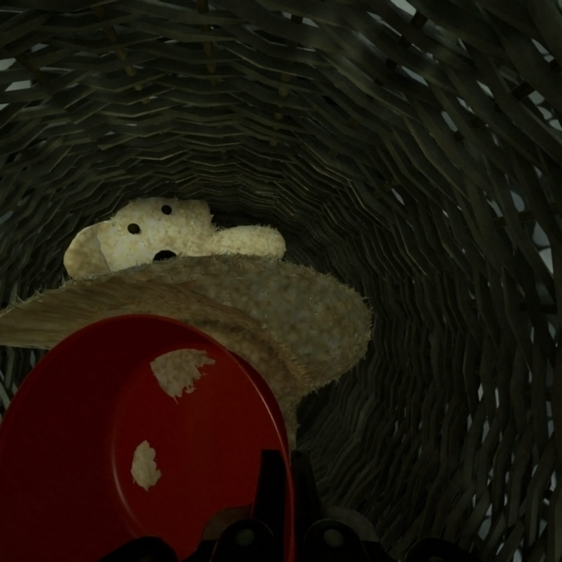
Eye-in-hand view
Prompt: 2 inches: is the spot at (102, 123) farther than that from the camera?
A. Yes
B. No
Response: A

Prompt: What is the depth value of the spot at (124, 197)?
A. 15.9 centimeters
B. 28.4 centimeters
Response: A

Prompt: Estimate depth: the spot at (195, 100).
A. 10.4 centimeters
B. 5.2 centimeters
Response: A

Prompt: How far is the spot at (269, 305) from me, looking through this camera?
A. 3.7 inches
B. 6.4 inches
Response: A

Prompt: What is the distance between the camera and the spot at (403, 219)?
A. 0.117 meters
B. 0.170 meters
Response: A

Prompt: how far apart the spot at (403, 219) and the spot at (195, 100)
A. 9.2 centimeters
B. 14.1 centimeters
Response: A

